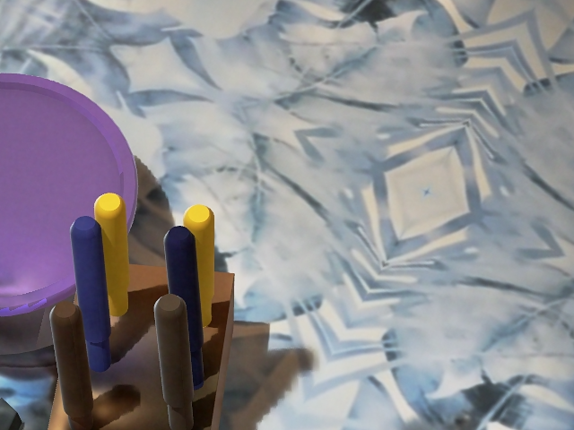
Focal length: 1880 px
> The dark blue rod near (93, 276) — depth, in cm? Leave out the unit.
90.5
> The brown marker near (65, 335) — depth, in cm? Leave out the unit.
87.1
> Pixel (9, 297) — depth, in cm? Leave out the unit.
96.9
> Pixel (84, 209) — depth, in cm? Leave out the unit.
100.3
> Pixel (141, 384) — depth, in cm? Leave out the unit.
95.1
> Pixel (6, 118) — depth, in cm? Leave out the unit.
103.1
